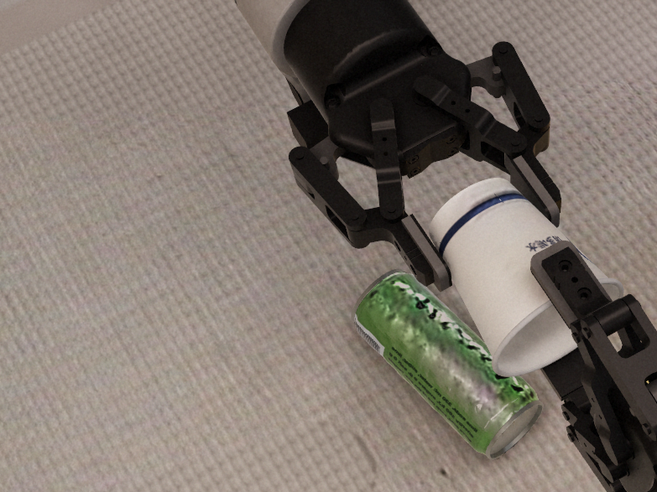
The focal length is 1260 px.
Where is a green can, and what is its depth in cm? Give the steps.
Position in the image: (437, 333)
Edges: (370, 285), (521, 437)
Apparent size = √((521 - 370)² + (437 - 285)²) = 214 px
True size ≈ 14.7 cm
Depth = focal length × true size / apparent size = 1260 × 14.7 / 214 = 86.6 cm
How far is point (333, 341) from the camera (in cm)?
91.3
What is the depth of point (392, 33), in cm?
65.7
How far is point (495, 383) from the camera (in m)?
0.83
